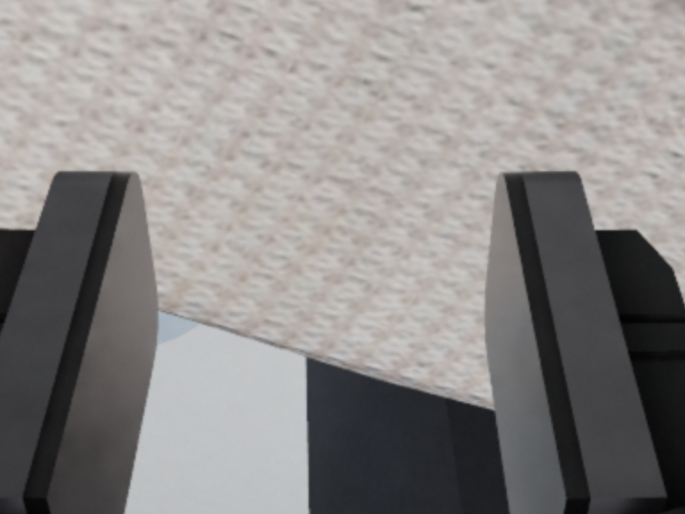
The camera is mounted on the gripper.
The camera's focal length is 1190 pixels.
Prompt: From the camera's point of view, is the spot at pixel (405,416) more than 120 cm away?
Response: No

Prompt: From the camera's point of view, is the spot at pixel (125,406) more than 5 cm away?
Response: Yes

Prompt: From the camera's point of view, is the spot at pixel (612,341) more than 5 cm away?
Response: Yes

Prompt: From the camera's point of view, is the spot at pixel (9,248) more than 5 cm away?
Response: Yes

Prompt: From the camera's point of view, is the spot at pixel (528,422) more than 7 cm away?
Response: Yes

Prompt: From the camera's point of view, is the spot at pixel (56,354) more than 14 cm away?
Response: No

